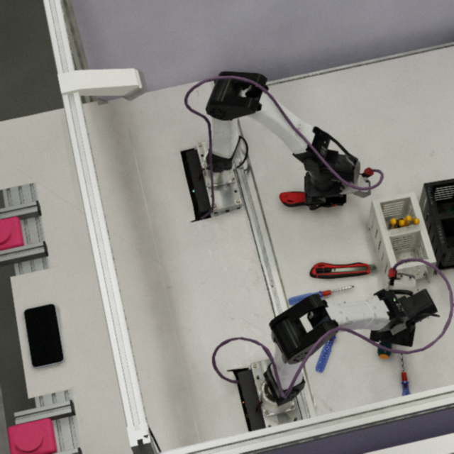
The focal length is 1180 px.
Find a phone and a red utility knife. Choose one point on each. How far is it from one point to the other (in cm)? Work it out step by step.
Phone: pixel (42, 338), depth ~ 285.7 cm
Red utility knife: pixel (291, 201), depth ~ 296.7 cm
Offset in the image plane ~ 69.6 cm
Depth offset = 296.7 - 285.7 = 11.0 cm
Straight-line distance = sqrt(offset in the image plane**2 + depth offset**2) = sqrt(69.6**2 + 11.0**2) = 70.5 cm
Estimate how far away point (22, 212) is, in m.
2.99
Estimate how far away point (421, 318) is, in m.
2.58
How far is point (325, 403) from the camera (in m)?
2.77
